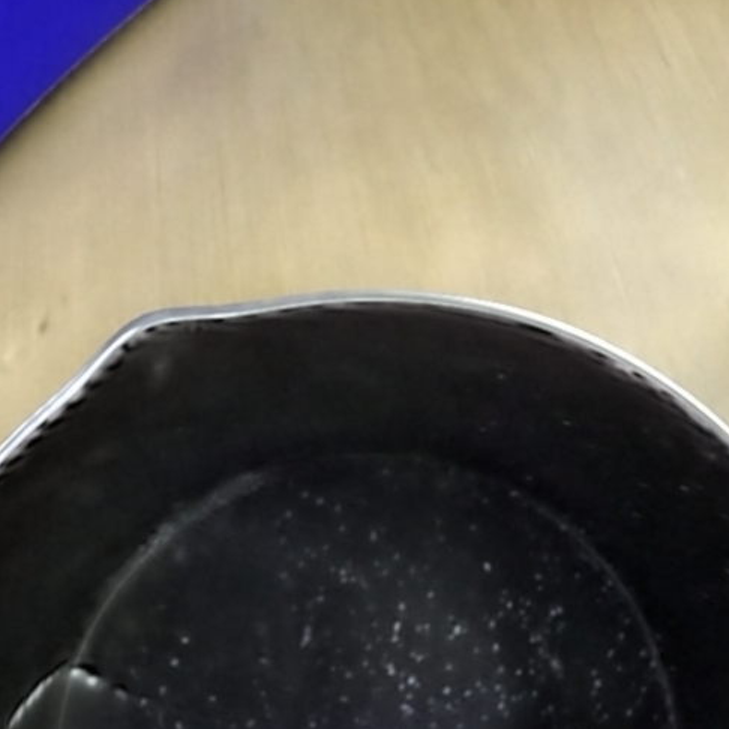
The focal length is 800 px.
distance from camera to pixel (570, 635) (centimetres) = 18.0
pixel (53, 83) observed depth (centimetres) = 24.0
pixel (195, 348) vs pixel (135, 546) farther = pixel (135, 546)
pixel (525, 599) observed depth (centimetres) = 18.4
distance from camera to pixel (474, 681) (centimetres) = 17.5
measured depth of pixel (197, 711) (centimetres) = 17.1
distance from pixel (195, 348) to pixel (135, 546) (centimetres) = 7.3
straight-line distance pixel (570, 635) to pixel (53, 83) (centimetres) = 22.9
